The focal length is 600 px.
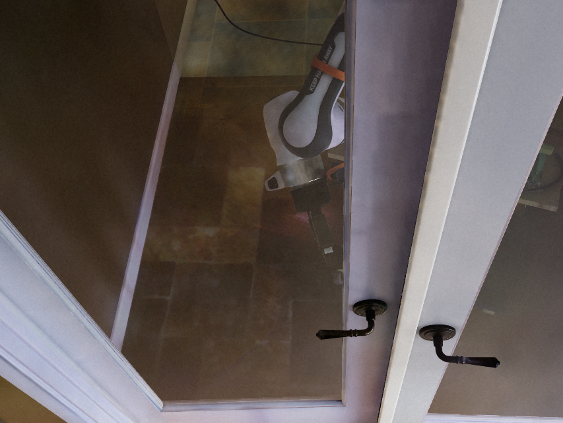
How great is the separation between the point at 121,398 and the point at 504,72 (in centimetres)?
142.3

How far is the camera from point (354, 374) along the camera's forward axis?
150.9 cm

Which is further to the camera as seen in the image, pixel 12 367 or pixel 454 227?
pixel 12 367

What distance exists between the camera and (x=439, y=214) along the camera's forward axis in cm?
79.4

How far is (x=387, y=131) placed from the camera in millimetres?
746

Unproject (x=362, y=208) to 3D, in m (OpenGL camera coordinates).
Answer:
(0.119, 0.004, -0.887)

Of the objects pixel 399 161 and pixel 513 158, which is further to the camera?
pixel 399 161

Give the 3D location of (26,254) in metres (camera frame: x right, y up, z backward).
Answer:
(-0.430, -0.073, -1.009)

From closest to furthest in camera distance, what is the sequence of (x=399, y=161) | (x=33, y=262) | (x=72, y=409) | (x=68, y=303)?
(x=399, y=161) < (x=33, y=262) < (x=68, y=303) < (x=72, y=409)

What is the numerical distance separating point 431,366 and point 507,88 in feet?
2.727

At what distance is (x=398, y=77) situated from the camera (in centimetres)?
67.0

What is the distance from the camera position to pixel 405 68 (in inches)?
25.94

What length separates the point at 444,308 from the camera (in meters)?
1.051

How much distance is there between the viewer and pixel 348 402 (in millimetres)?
1714

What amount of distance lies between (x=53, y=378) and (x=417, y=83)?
1.071m

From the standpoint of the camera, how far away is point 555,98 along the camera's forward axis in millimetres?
620

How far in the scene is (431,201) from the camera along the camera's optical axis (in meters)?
0.771

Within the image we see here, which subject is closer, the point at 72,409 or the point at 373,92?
the point at 373,92

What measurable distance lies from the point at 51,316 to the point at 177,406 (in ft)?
2.289

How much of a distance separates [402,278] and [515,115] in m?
0.486

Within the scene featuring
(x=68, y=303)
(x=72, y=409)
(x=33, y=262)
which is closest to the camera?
(x=33, y=262)

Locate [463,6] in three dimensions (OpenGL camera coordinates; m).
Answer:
(0.159, 0.179, -0.524)

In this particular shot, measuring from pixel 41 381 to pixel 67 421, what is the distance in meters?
0.274
